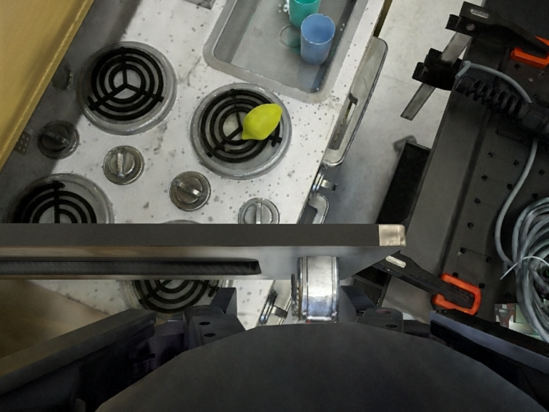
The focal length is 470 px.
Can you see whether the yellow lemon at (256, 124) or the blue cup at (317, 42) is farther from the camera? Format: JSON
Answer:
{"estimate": "blue cup"}
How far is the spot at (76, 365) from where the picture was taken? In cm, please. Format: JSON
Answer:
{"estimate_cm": 10.5}
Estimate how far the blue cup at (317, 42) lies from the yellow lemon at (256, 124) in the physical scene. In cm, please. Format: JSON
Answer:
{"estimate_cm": 23.3}
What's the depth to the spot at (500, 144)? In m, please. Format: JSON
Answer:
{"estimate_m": 0.463}
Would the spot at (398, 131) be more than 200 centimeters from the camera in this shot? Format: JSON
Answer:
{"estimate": false}
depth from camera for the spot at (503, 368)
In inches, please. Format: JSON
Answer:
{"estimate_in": 4.3}
